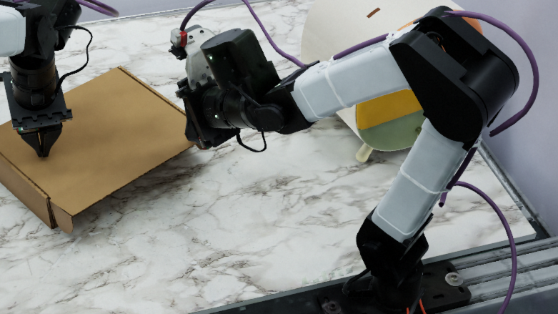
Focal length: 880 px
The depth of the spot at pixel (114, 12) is 4 feet.
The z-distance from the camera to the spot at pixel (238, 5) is 6 feet.
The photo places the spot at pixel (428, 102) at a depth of 3 feet.
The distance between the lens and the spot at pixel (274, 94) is 3 feet.
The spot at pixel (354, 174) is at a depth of 4 feet.
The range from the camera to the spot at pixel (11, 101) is 4 feet.
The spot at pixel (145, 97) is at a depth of 5 feet.
